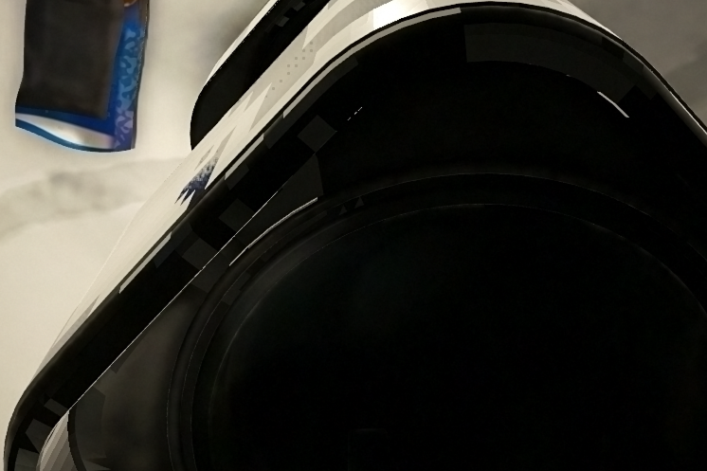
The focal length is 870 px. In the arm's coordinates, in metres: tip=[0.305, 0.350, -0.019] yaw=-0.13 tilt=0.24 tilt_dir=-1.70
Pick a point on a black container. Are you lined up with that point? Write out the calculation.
Black container: pixel (579, 334)
Spot straight below the gripper: (451, 303)
Error right in the image ≈ 0.032 m
Error up in the image ≈ -0.003 m
Image right, in the arm's axes = (cos(yaw), sin(yaw)) = (cos(-0.13), sin(-0.13)) = (0.992, -0.130)
Image up, in the arm's axes = (-sin(yaw), cos(yaw)) = (0.130, 0.992)
Move = error right × image right + error up × image up = 0.032 × (0.992, -0.130) + (-0.003) × (0.130, 0.992) = (0.031, -0.007) m
Goal = tip + move = (0.305, 0.350) + (0.031, -0.007) = (0.336, 0.343) m
Length of the move = √(0.031² + (-0.007)²) = 0.032 m
Lined up (within 0.02 m)? 0.032 ≥ 0.02, so no
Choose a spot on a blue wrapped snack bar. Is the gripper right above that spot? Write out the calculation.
Blue wrapped snack bar: pixel (65, 109)
Spot straight below the gripper: (451, 303)
Error right in the image ≈ -0.144 m
Error up in the image ≈ -0.001 m
Image right, in the arm's axes = (cos(yaw), sin(yaw)) = (cos(-0.13), sin(-0.13)) = (0.992, -0.130)
Image up, in the arm's axes = (-sin(yaw), cos(yaw)) = (0.130, 0.992)
Move = error right × image right + error up × image up = -0.144 × (0.992, -0.130) + (-0.001) × (0.130, 0.992) = (-0.143, 0.018) m
Goal = tip + move = (0.305, 0.350) + (-0.143, 0.018) = (0.162, 0.368) m
Length of the move = √((-0.143)² + 0.018²) = 0.144 m
Lined up (within 0.02 m)? 0.144 ≥ 0.02, so no
